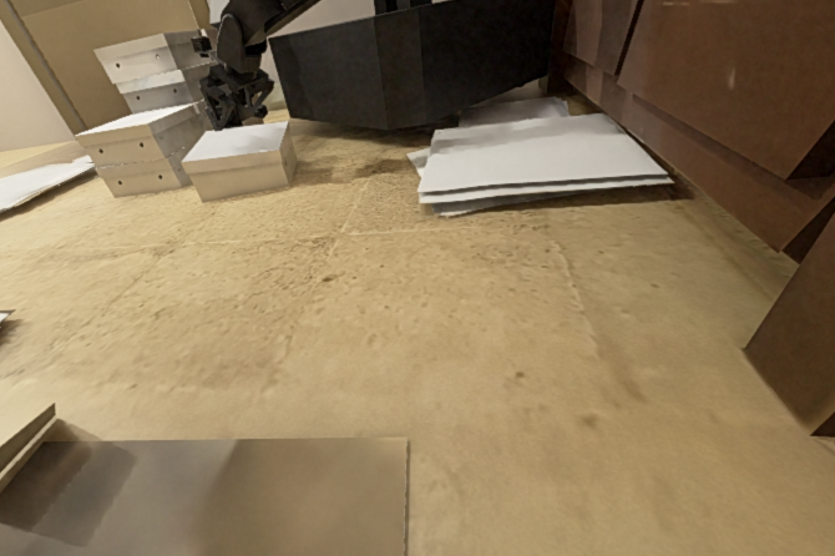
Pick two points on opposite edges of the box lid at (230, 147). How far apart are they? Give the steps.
Real size ≈ 21.1 cm
Edge pixels: (188, 153), (288, 141)
Apparent size = √((288 - 188)² + (153 - 141)²) = 101 px
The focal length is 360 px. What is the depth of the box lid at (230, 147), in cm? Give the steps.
Distance = focal length × real size / apparent size = 360 × 21.1 / 101 = 75.2 cm
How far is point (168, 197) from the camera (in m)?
0.858
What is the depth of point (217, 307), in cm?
45.9
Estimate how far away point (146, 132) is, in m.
0.810
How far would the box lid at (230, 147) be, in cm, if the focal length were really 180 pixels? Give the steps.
Distance = focal length × real size / apparent size = 180 × 21.1 / 101 = 37.6 cm
